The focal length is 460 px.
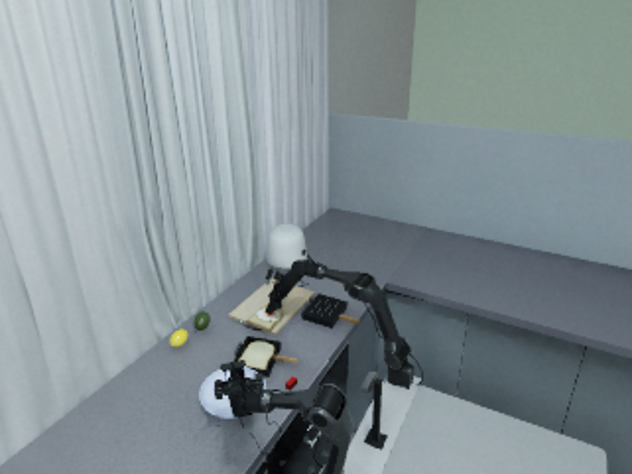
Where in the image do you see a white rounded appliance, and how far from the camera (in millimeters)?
[284,240], 2203 millimeters

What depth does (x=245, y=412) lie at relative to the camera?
1.22 meters

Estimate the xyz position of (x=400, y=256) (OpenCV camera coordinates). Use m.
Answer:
(0.417, 0.103, 2.394)

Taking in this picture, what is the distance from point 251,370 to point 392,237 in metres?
1.24

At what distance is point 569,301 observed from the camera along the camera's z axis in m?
2.06

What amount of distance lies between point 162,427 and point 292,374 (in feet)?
1.51

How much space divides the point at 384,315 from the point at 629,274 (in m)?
1.32

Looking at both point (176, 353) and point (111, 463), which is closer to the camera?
point (111, 463)

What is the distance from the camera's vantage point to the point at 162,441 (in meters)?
1.40

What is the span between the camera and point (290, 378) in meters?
1.61

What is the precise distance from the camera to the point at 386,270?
227.7 cm

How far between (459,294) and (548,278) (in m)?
0.45

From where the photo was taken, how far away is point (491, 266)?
2.31m

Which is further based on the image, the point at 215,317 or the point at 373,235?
the point at 373,235

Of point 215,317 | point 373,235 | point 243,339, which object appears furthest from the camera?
point 373,235

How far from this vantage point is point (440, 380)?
235.1 centimetres

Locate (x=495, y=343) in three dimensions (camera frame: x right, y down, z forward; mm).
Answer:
(774, 468, 2138)

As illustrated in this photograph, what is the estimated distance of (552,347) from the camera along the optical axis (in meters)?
2.04
